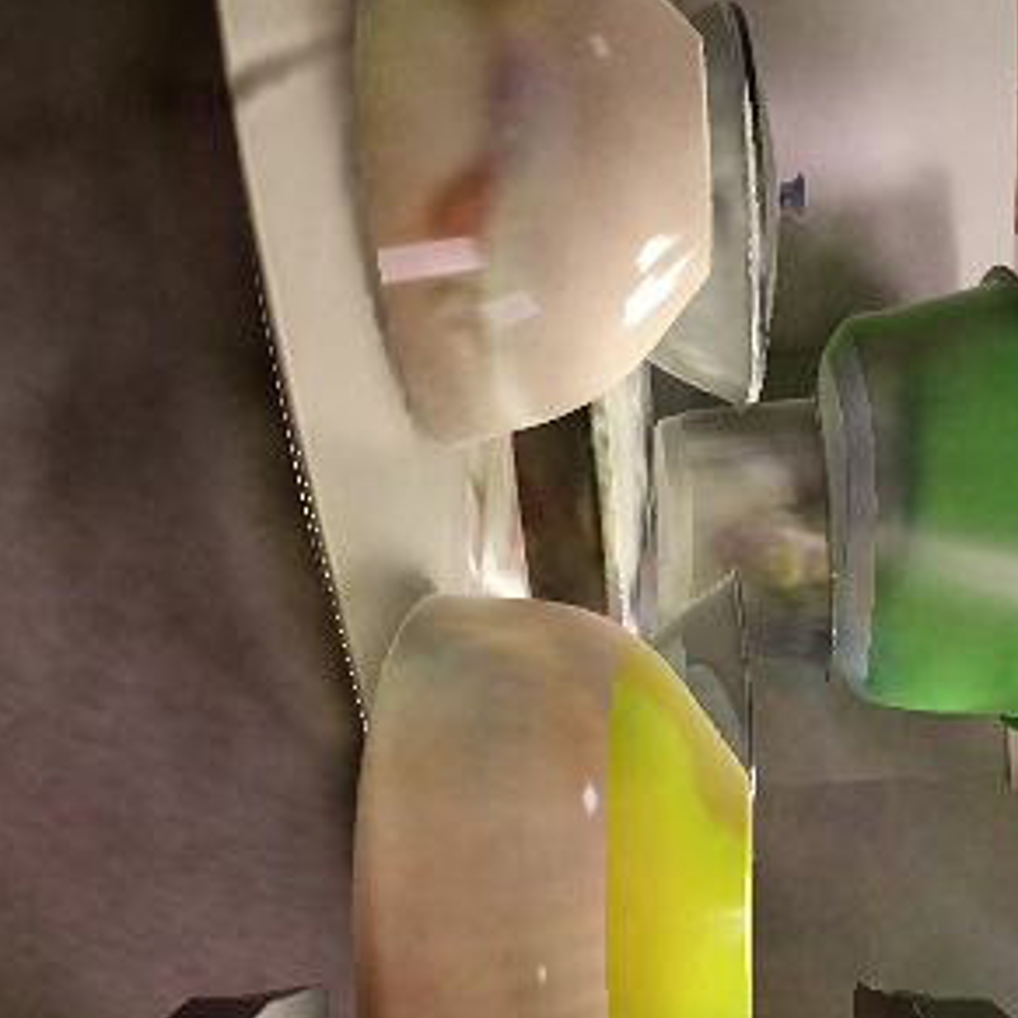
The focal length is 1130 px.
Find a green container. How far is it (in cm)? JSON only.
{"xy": [995, 515], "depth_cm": 66.9}
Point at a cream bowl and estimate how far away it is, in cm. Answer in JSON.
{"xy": [550, 117], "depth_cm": 20.2}
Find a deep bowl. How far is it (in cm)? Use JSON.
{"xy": [610, 960], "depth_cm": 19.3}
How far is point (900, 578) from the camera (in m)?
0.701
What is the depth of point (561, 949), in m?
0.189
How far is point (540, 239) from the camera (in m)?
0.211
